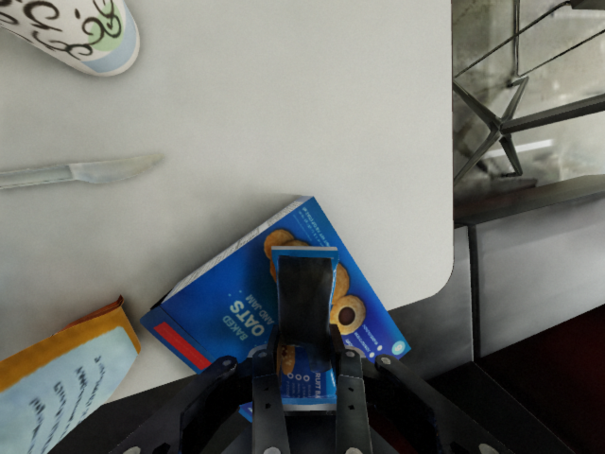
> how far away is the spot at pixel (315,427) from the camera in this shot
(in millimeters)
79mm
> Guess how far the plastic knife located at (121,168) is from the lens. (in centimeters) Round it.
16cm
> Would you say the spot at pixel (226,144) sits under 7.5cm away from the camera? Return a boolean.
False
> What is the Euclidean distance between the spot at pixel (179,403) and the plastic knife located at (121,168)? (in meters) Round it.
0.17m
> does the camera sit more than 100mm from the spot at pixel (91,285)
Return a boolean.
True
